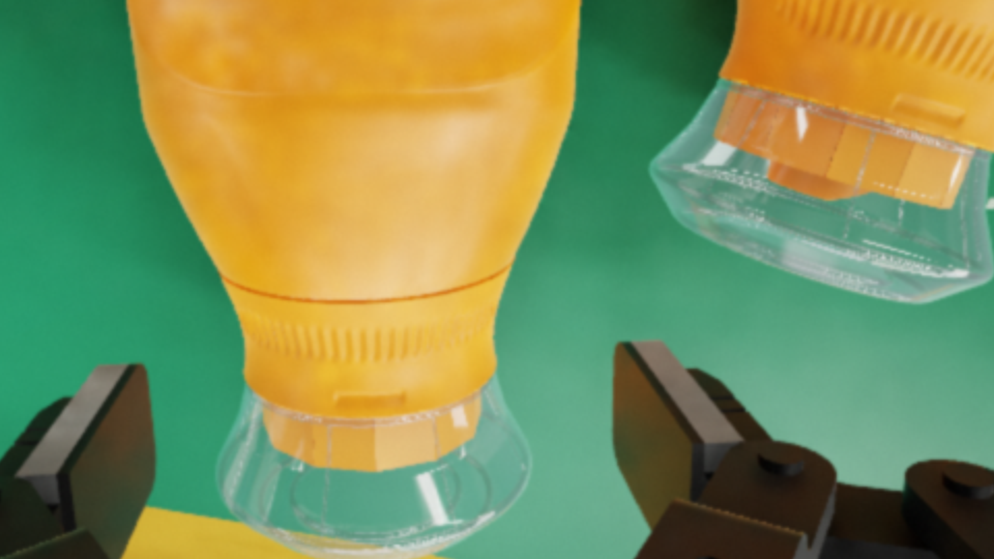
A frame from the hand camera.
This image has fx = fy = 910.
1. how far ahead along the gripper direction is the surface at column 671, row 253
6.2 cm
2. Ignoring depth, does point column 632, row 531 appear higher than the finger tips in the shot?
no
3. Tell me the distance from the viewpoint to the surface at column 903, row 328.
22.0 cm
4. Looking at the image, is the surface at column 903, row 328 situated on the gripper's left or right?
right
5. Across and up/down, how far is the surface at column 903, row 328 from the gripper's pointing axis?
right: 12.6 cm, down: 1.3 cm
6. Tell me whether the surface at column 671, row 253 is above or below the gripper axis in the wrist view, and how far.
up: 0.7 cm
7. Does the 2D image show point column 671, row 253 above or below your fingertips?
above
